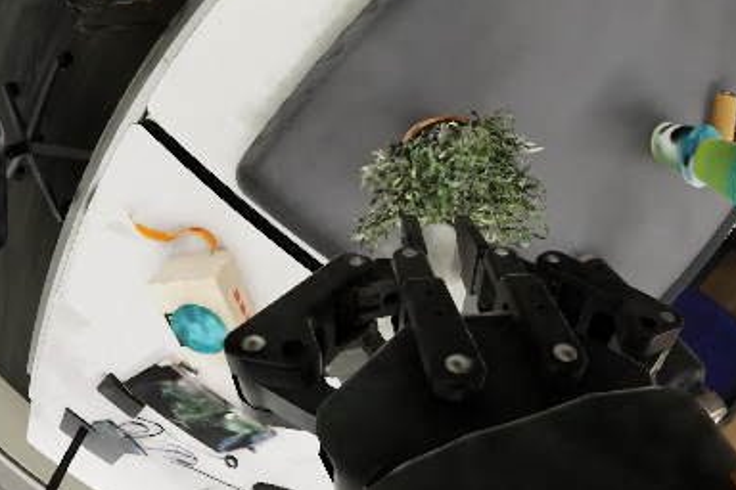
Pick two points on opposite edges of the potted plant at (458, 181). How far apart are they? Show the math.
Real size ≈ 11.6 cm
Edges: (371, 187), (532, 177)
Size in the image = √((532 - 371)² + (187 - 177)²) = 161 px
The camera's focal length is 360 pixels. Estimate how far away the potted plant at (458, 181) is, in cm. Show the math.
Depth = focal length · real size / size in the image = 360 · 11.6 / 161 = 25.9 cm
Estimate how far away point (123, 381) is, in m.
0.498
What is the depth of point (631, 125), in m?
0.357
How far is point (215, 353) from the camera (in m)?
0.374
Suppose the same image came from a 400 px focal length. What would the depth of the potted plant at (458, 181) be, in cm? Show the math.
Depth = focal length · real size / size in the image = 400 · 11.6 / 161 = 28.8 cm
